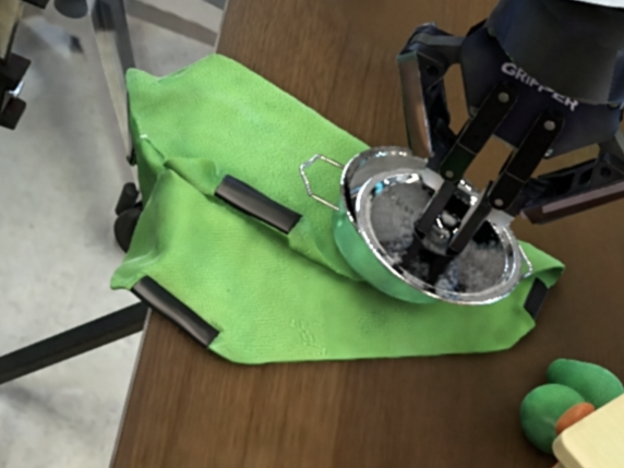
(1) What's the range from the camera to point (33, 44)?
Solution: I'd say 1860 millimetres.
(2) What's the range from the camera to point (207, 354)?
Solution: I'd say 676 millimetres.
(3) What's the range from the camera to point (115, 291)?
Solution: I'd say 1622 millimetres.
(4) What's the range from the camera to point (534, 123)?
Solution: I'd say 643 millimetres.
(5) What's the range from the camera to point (445, 254)?
Solution: I'd say 703 millimetres.
